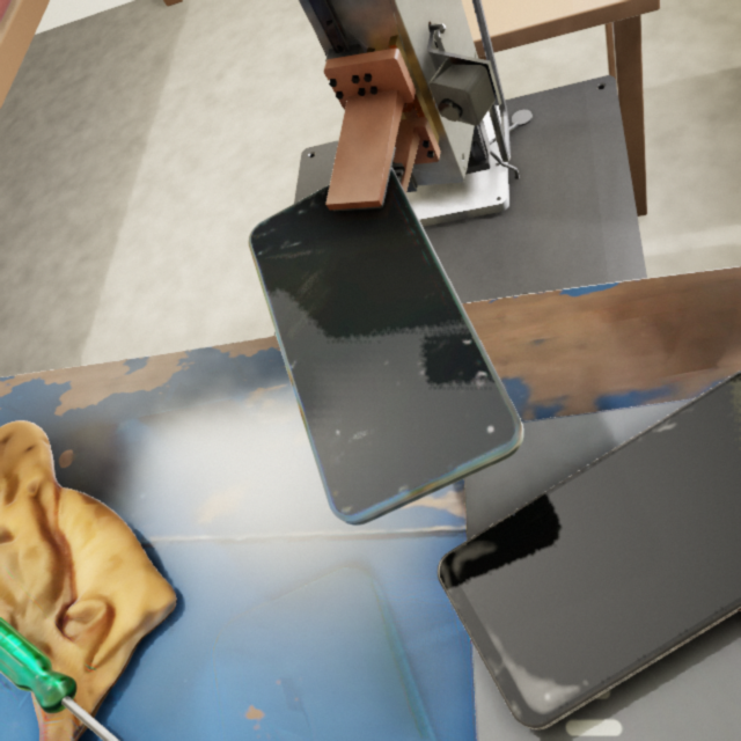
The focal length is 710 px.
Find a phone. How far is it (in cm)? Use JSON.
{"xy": [378, 405], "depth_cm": 27.9}
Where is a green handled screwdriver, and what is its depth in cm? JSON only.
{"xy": [61, 687], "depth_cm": 34.5}
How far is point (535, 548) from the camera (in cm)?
29.2
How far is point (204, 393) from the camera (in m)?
0.43
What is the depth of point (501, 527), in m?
0.30
